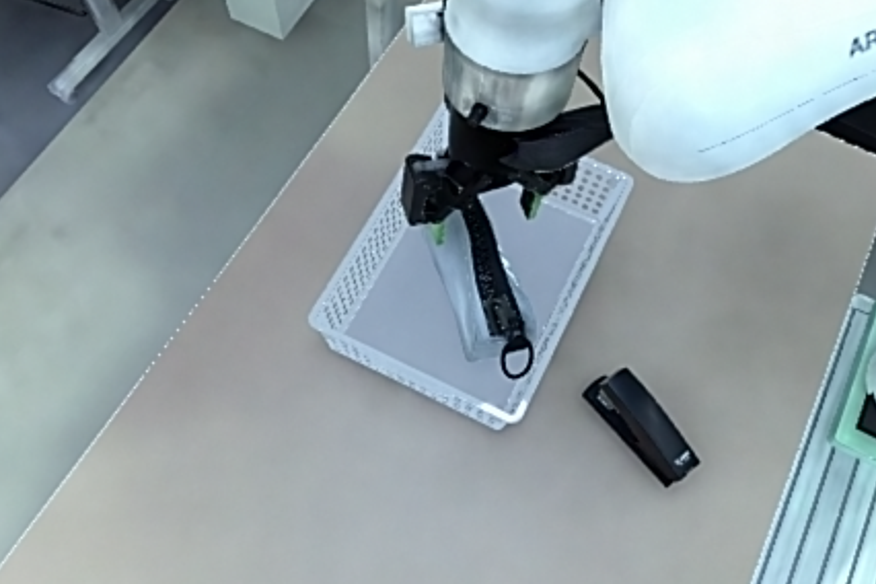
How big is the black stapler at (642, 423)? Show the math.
Real span ~ 11.7 cm
Opposite edges: (600, 377), (687, 472)
Span in pixels = sqrt((687 - 600)**2 + (472 - 377)**2) = 129 px
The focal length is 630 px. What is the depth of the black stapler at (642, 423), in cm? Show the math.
Distance from the camera = focal length * real span / span in pixels = 630 * 11.7 / 129 = 57.1 cm
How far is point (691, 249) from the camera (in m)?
0.70
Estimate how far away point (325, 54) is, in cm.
190.3
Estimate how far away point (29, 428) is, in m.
1.51
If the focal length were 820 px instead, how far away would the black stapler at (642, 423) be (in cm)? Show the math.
Distance from the camera = focal length * real span / span in pixels = 820 * 11.7 / 129 = 74.4 cm
